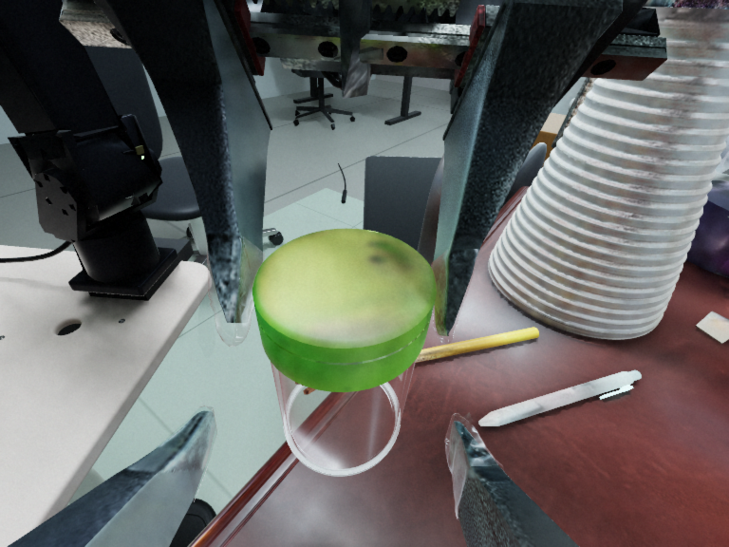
**Question:** What is the depth value of the small jar at 320,297? I need it in metres. Leave out the unit.
**Answer:** 0.083

**Question:** How far from the camera would you say the small pale rectangle at 713,321 is? I need it in metres. Leave out the unit.
**Answer:** 0.320

**Question:** How far from the camera would you say the spot at 396,445 is? I need it in metres. Leave out the unit.
**Answer:** 0.217

**Question:** If I drew a straight line from the small jar at 320,297 to the small pale rectangle at 713,321, how long would it be? I need it in metres. Leave out the unit.
**Answer:** 0.415

**Question:** From where this photo was taken, how far away is the spot at 403,330? I need it in metres. Leave out the unit.
**Answer:** 0.078

**Question:** Let me know the depth of the spot at 28,289. I need it in metres. Leave out the unit.
**Answer:** 0.333

